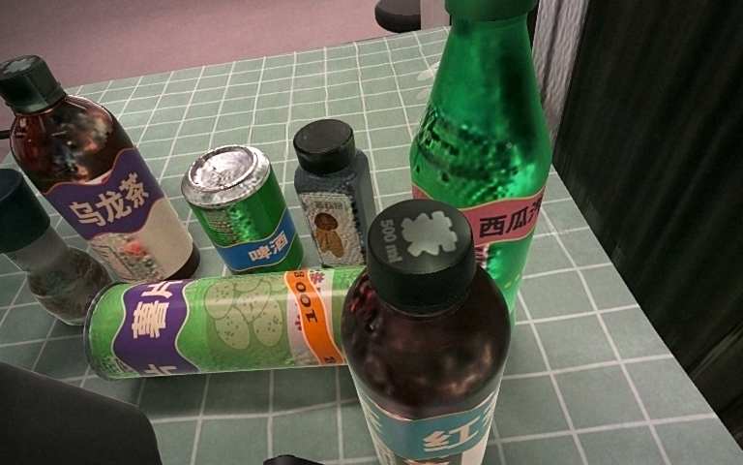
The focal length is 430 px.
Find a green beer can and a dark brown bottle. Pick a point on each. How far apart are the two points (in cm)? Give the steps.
Green beer can: pixel (255, 212), depth: about 28.6 cm
Dark brown bottle: pixel (66, 147), depth: about 25.6 cm
Gap in the image plane: about 11.1 cm
Depth gap = 28.6 - 25.6 = 3.0 cm
Distance = sqrt(gap in the image plane^2 + depth gap^2) = sqrt(11.1^2 + 3.0^2) = 11.5 cm
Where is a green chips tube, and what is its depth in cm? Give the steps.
Location: (183, 333)
Edges: (222, 276), (228, 371)
Size in the image = sqrt((228 - 222)^2 + (371 - 276)^2) = 95 px
True size: about 6.1 cm
Depth = focal length * true size / size in the image = 430 * 6.1 / 95 = 27.6 cm
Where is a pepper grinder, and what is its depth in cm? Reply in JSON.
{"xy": [59, 294], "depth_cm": 31.8}
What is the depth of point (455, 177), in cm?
17.0
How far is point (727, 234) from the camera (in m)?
0.534
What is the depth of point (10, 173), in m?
0.283
